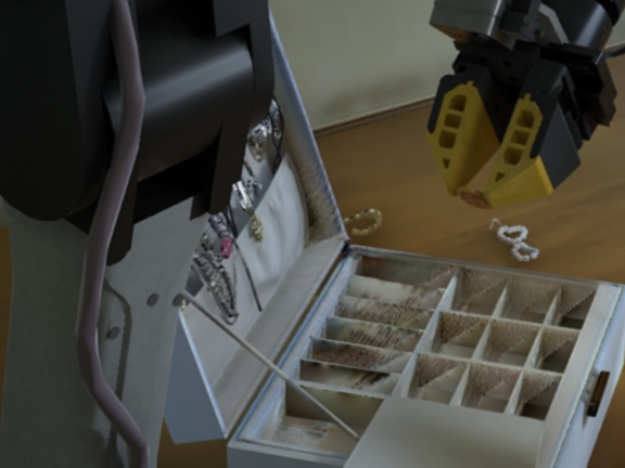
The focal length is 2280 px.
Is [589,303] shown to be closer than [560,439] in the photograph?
No

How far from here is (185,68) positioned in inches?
30.40

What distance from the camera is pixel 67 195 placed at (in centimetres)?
75.8

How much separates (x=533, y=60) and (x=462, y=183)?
8.5cm

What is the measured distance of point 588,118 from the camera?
137.7 cm

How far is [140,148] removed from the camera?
2.505ft

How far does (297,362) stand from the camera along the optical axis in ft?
4.149

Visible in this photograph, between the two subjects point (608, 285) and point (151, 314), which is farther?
point (608, 285)

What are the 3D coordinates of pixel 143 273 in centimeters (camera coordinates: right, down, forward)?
(-6.0, 1.4, 81.2)

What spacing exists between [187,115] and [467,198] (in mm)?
597

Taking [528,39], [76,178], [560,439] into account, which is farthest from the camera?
[528,39]

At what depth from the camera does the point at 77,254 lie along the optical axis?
79.1cm

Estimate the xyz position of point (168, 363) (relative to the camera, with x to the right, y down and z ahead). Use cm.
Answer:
(-5.4, 4.9, 86.0)

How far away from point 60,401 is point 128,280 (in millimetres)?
66

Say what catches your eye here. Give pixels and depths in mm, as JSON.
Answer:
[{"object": "beaded necklace", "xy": [225, 245], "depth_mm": 1250}]

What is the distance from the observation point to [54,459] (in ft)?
2.827

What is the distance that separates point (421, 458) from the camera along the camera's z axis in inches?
44.78

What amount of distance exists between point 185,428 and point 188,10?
45.0 cm
